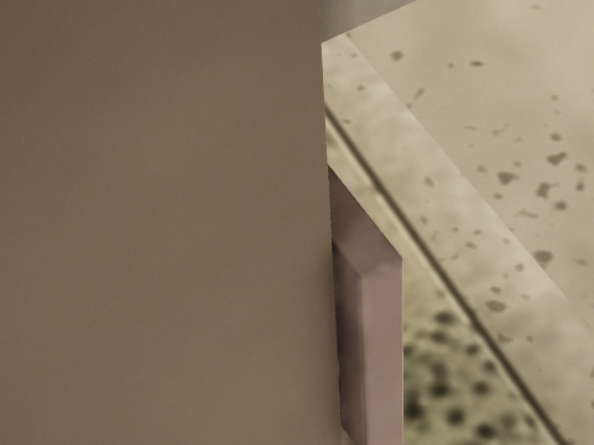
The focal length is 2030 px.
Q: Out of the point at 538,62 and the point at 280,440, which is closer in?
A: the point at 280,440
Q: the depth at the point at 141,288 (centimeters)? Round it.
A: 72 centimetres
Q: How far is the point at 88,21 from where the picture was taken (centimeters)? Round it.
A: 61 centimetres
